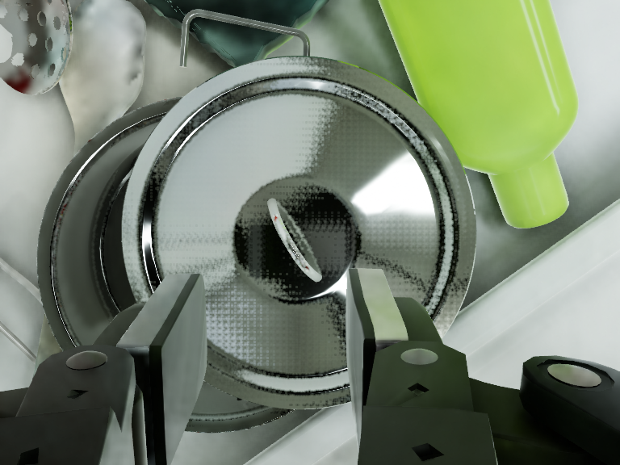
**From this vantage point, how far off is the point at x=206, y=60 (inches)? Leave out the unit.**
8.5

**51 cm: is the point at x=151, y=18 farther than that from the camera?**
no

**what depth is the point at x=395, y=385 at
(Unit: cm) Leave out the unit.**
8.0

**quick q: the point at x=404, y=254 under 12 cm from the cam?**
no

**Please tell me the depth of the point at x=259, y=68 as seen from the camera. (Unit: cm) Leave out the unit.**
17.6

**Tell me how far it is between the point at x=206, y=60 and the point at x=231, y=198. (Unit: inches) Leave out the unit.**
2.4

